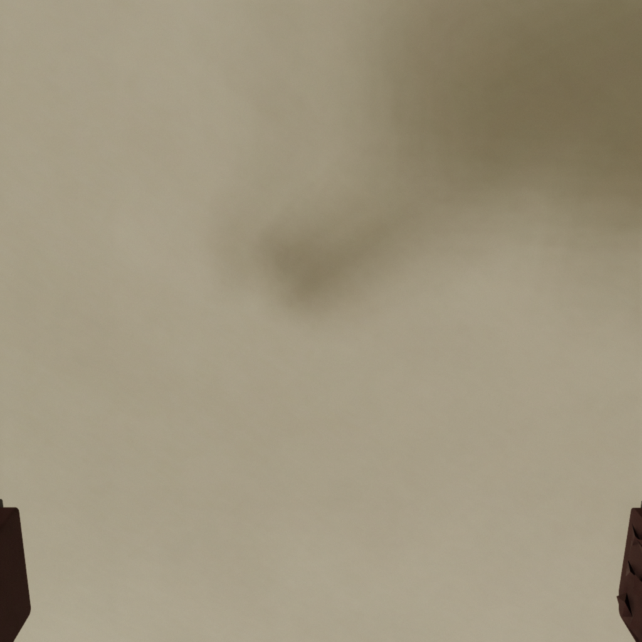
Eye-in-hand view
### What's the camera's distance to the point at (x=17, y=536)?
approximately 4.4 inches

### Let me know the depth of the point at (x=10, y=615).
approximately 4.3 inches

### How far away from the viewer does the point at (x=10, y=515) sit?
approximately 4.3 inches

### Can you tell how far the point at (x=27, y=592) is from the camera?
approximately 4.6 inches

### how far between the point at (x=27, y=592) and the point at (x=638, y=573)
approximately 3.7 inches

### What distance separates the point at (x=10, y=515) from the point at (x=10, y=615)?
approximately 0.6 inches

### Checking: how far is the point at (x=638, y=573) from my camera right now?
approximately 4.3 inches

